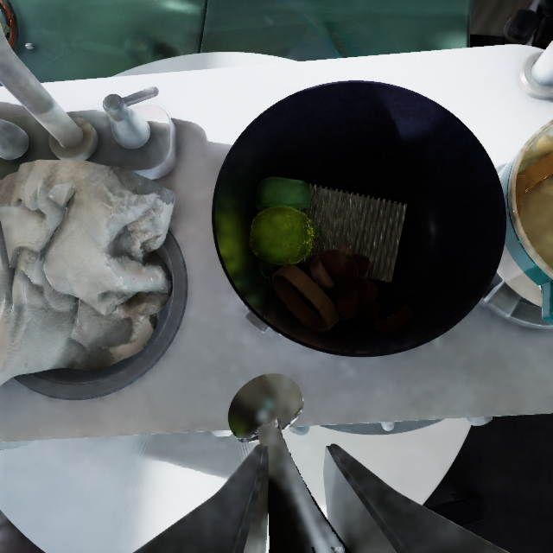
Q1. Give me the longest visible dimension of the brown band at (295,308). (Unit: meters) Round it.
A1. 0.05

